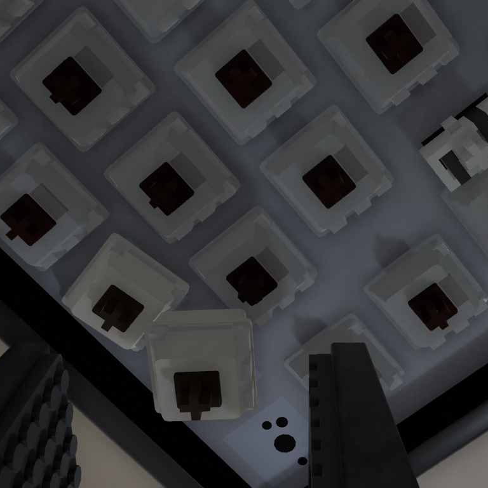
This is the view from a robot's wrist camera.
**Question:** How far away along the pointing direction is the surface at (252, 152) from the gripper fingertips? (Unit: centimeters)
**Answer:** Something like 2.3 centimeters.

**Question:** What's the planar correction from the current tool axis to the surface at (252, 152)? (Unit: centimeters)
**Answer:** Move 0.8 centimeters right and 3.4 centimeters up.

